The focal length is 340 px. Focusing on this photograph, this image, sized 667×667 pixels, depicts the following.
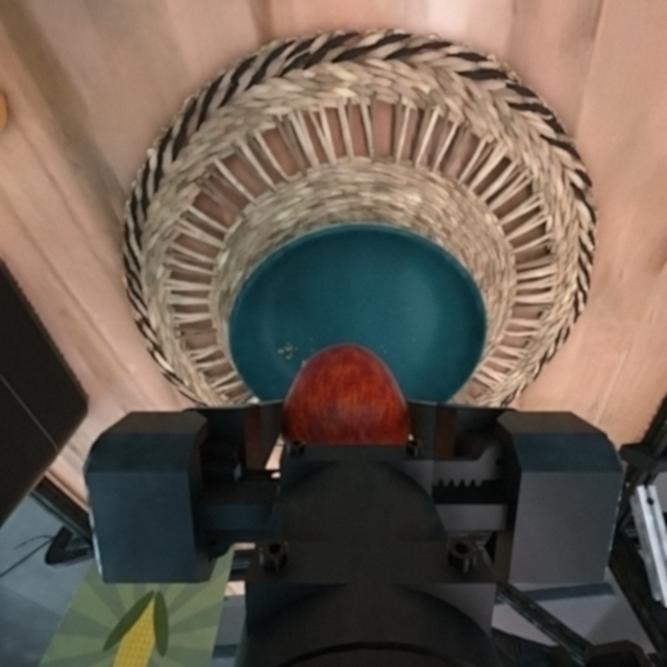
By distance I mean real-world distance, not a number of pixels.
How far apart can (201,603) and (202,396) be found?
0.29m

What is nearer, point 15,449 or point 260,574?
point 260,574

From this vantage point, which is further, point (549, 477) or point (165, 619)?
point (165, 619)

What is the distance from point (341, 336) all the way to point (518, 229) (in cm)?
15.5

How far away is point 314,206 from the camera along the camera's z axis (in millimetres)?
233

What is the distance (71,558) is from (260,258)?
54.3 cm

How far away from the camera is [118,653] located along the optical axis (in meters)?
0.36

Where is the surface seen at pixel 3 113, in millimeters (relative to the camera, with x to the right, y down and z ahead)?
(-196, -131, 200)

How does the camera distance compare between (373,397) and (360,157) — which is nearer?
(373,397)

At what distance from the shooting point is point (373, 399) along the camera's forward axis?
171 mm

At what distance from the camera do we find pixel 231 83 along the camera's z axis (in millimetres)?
192

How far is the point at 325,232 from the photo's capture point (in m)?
0.20

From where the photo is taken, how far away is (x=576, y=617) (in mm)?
927

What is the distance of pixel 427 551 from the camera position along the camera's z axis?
7.1cm

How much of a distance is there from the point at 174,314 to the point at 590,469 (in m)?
0.28

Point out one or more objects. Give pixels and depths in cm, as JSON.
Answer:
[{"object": "round woven placemat", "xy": [190, 157], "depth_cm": 21.3}]

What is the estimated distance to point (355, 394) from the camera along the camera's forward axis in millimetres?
170

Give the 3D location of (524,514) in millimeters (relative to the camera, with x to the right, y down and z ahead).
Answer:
(64, 61, 113)
